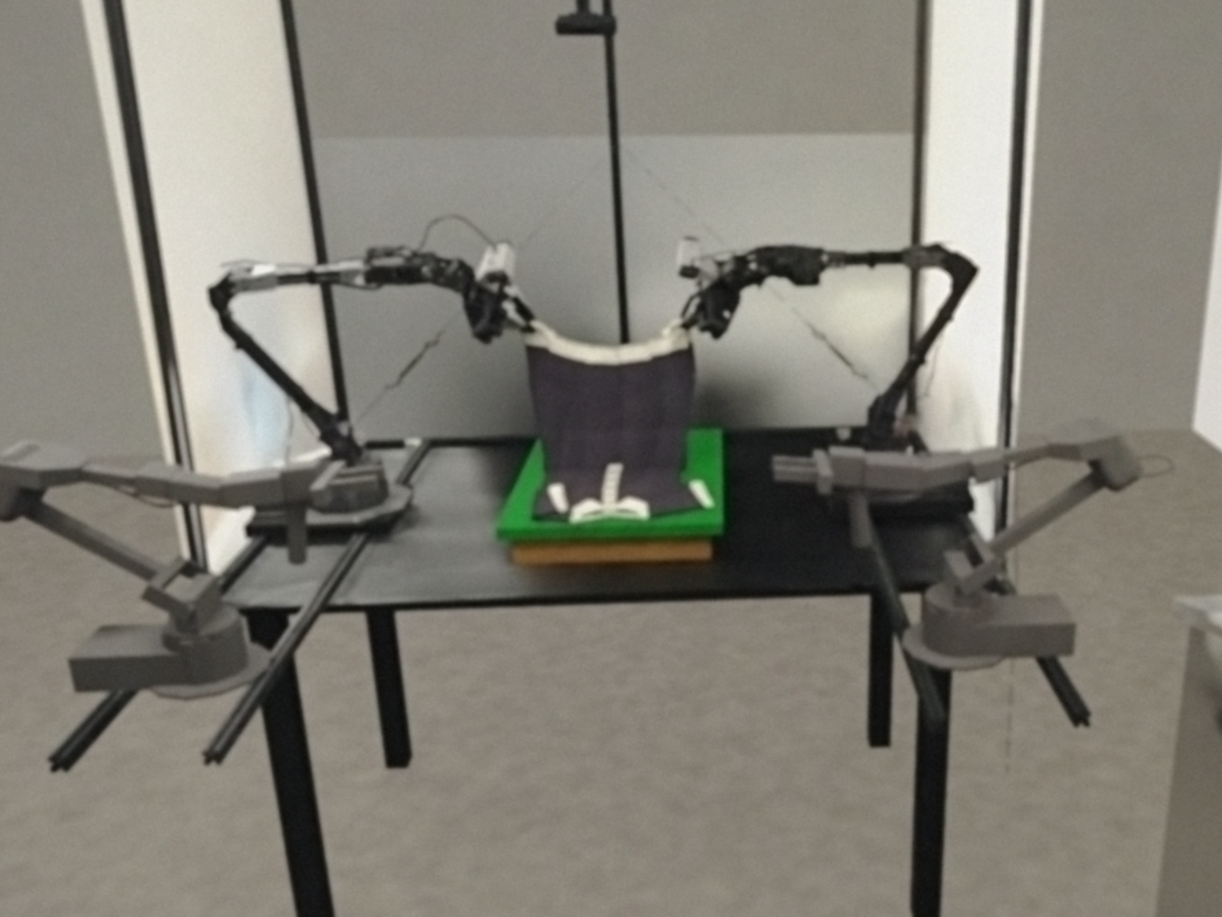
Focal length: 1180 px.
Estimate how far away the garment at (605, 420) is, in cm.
213.5
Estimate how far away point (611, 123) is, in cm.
230.0
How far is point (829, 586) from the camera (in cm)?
182.9
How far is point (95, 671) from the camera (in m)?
1.482
